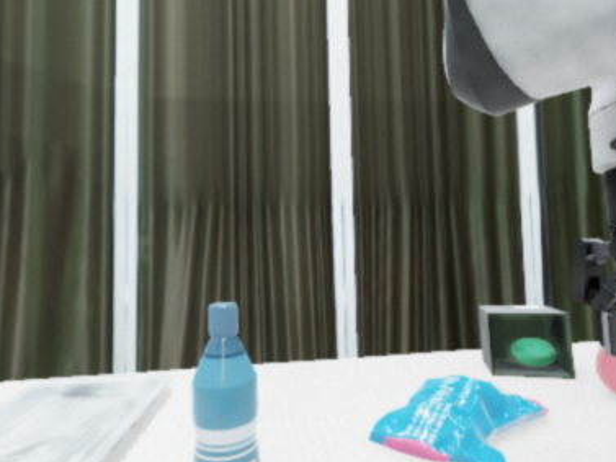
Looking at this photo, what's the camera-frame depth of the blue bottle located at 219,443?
225 millimeters.

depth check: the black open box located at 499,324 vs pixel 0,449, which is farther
The black open box located at 499,324.

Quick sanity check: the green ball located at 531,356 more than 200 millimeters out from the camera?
Yes.

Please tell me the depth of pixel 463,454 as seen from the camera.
320 millimeters.

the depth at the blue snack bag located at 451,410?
346 millimeters.

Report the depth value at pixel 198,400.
230 millimeters.

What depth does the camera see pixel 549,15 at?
241 millimeters.

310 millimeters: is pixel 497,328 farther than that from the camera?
Yes.

